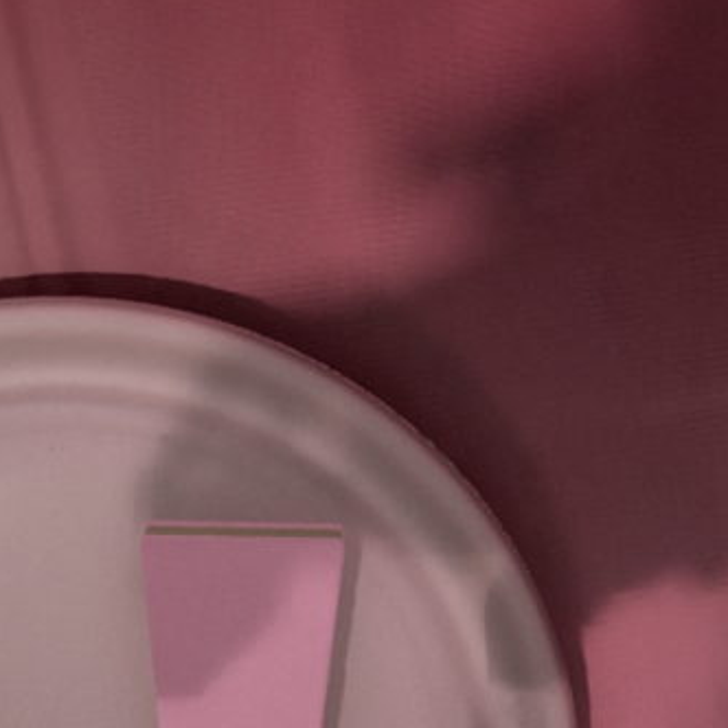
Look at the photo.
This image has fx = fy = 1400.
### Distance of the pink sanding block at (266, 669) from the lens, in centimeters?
20.8 cm from the camera.

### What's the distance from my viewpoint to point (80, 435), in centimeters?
Maybe 20.9 cm.

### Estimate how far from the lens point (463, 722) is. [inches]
8.7 in or so.

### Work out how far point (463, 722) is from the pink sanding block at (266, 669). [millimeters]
Around 34 mm.

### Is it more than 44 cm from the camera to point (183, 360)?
Nope

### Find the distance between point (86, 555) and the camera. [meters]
Maybe 0.213 m.

